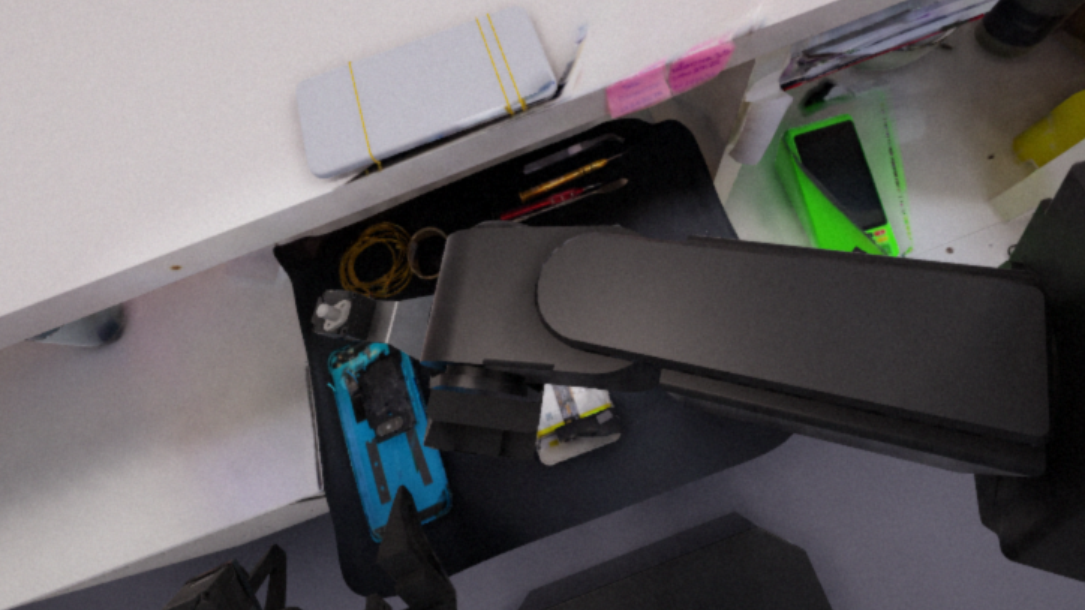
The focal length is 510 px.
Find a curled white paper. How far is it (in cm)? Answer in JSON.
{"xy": [763, 98], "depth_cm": 41.8}
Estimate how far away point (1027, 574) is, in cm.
106.4
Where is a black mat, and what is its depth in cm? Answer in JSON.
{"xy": [679, 206], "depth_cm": 47.2}
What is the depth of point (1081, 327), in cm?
13.0
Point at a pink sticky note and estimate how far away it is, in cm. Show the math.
Position in the image: (624, 102)
Edges: (608, 105), (666, 82)
Apparent span = √((666 − 608)² + (105 − 82)²) = 62 px
Actual span ≈ 3.9 cm
Distance = focal length × actual span / apparent span = 510 × 3.9 / 62 = 32.1 cm
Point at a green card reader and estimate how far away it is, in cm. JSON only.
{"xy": [839, 162], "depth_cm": 57.5}
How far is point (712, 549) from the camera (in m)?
0.932
